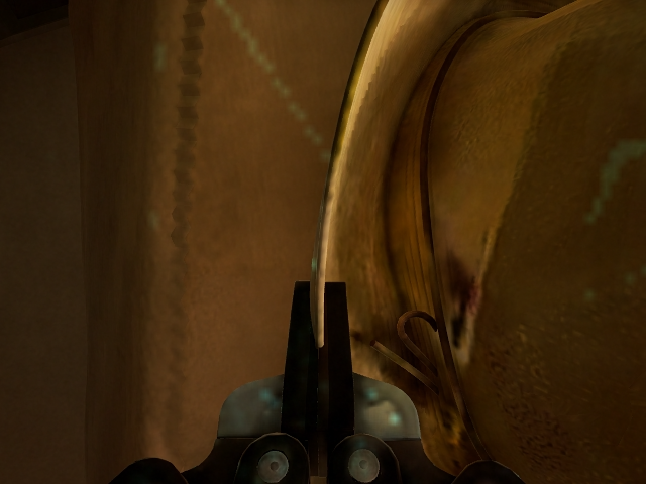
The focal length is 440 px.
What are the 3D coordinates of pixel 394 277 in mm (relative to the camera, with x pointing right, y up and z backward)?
(25, -13, -158)

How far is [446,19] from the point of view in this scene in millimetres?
149

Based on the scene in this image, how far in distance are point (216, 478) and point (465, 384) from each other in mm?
89

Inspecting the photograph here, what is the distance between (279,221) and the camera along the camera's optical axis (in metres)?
0.185

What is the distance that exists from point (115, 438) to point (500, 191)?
199mm

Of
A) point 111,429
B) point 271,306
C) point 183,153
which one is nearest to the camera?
point 183,153

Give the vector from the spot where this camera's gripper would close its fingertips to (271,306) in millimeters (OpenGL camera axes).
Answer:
(-21, -11, -76)

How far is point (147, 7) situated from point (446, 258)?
0.462 feet

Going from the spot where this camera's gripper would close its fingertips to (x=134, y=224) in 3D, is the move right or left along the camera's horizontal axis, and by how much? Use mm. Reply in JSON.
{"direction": "left", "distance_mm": 75}

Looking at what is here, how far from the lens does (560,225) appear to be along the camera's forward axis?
0.107 meters

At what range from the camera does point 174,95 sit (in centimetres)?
16.4

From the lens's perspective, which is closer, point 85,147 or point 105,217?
point 105,217

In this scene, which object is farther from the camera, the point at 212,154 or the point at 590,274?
the point at 212,154

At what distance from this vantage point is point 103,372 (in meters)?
0.223

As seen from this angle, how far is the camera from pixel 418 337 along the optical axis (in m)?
0.154

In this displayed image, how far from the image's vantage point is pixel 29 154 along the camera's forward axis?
775mm

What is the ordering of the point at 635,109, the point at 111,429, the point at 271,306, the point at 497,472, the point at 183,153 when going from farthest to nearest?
the point at 111,429
the point at 271,306
the point at 183,153
the point at 635,109
the point at 497,472

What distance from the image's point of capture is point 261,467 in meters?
0.071

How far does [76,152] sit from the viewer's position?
81.0 centimetres

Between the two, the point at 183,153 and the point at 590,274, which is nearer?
the point at 590,274

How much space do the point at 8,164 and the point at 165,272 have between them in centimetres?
77.4

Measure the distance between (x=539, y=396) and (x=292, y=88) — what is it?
0.451 feet

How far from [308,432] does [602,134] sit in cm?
9.1

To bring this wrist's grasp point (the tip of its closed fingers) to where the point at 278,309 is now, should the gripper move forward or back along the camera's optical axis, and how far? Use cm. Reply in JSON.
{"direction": "forward", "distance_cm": 7.8}

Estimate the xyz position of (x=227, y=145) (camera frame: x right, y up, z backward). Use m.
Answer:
(-0.036, 0.036, -0.168)

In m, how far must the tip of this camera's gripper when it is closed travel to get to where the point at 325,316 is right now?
0.016

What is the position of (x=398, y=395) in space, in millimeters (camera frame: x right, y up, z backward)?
(15, -30, -86)
